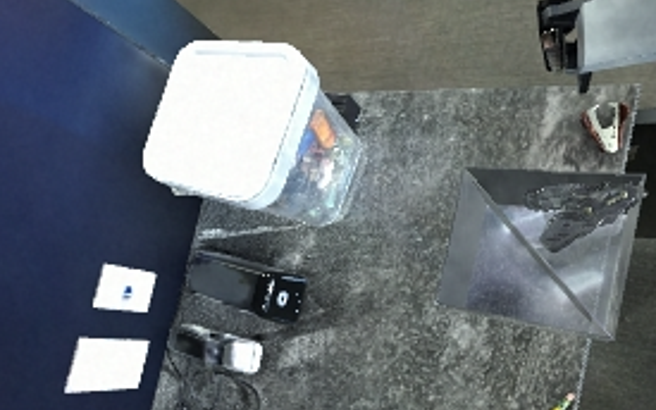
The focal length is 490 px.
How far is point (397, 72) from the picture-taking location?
1.78 metres

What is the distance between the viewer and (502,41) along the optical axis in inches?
65.31

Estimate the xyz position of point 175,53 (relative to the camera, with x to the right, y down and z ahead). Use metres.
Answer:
(-0.266, -0.248, 0.801)

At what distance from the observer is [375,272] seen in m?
0.72

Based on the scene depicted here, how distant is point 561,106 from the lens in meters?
0.68

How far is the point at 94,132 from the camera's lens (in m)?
0.67

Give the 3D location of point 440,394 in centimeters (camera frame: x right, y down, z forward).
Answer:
(13.1, 24.7, 64.6)

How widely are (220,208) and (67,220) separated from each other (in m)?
0.28

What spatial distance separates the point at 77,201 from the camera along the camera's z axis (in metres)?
0.65

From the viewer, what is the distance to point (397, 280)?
0.71m

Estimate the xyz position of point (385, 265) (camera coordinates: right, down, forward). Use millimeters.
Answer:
(68, 91, 720)

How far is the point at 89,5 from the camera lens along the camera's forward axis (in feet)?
2.13

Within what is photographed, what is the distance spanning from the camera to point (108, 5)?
677 mm
